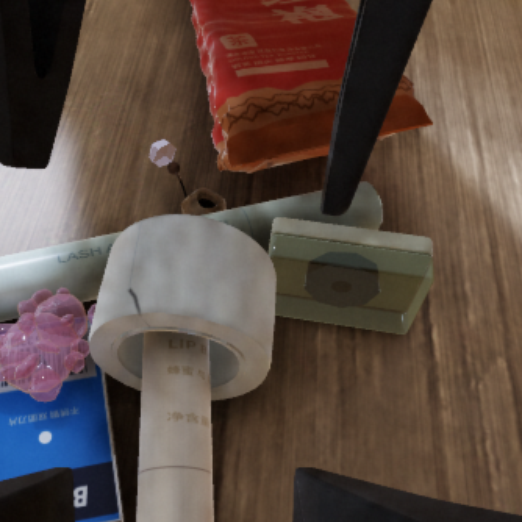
Say whether the small pale green box @ (338, 275) is less than 5.4 cm from the pincer tips. Yes or no?
No
Say whether the spot at (55, 83) is less than 16 cm from the pincer tips. Yes or no?
Yes
Say whether the spot at (117, 366) is less than 7.1 cm from the pincer tips. Yes or no?
Yes
